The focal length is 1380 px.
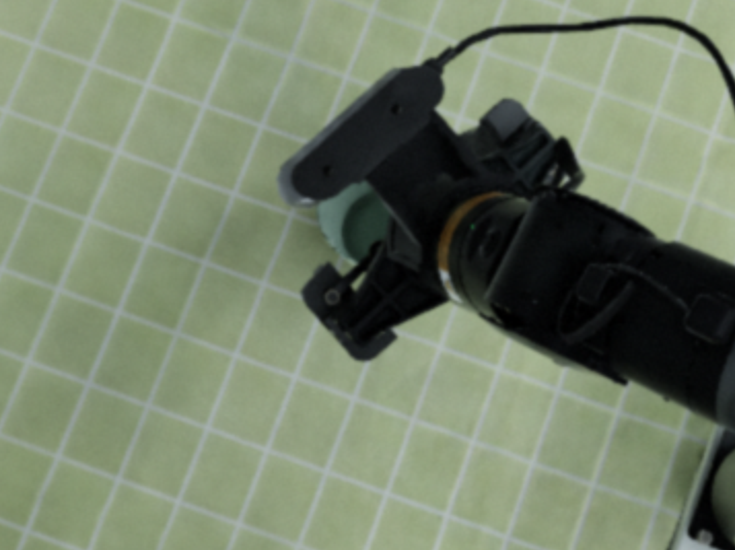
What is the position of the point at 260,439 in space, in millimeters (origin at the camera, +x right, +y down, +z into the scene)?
(-66, 102, 867)

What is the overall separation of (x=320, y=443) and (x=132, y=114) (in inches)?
9.70

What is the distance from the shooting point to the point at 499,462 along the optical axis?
859 mm

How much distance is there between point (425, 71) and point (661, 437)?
13.21 inches

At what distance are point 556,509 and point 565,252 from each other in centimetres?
36.3

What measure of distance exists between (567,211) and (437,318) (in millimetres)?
351

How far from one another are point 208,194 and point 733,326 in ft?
1.573

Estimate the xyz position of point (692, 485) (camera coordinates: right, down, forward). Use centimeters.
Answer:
(20.5, 13.3, 86.2)

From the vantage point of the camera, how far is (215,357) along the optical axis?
877mm

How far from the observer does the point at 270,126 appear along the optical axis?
2.959 feet

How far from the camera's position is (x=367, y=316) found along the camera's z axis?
680 millimetres

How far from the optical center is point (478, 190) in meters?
0.635

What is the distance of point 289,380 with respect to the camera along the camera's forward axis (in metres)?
0.873

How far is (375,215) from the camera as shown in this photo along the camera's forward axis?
2.906ft

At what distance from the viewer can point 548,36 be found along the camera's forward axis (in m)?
0.906

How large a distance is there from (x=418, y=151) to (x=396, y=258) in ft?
0.191

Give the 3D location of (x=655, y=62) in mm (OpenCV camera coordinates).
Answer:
(191, -141, 900)

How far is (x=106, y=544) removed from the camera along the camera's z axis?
860mm
